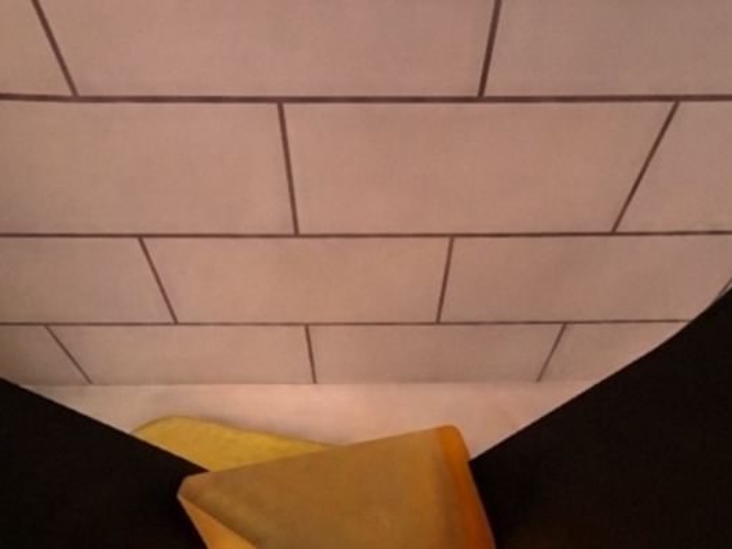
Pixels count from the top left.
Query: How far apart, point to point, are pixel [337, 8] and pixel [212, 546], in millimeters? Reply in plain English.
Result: Around 115 mm.
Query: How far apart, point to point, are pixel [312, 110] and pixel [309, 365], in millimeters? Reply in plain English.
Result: Around 96 mm.
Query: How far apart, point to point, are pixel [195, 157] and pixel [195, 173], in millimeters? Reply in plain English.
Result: Around 5 mm.
